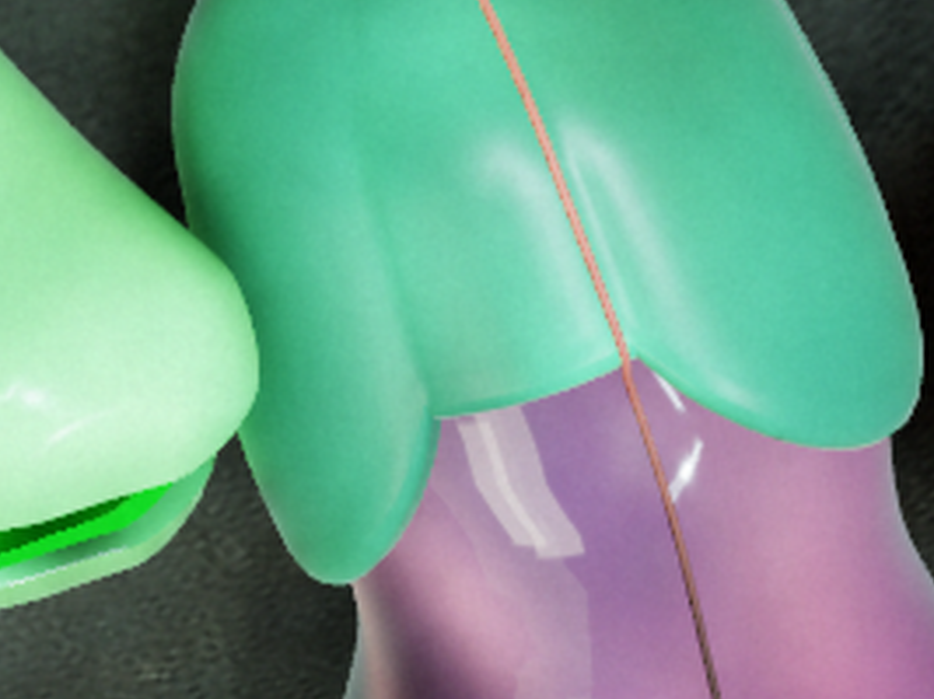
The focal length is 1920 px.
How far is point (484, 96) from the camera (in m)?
0.071
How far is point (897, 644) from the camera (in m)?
0.087
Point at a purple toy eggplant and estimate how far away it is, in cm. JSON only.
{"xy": [606, 207], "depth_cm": 7.2}
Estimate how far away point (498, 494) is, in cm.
7.7
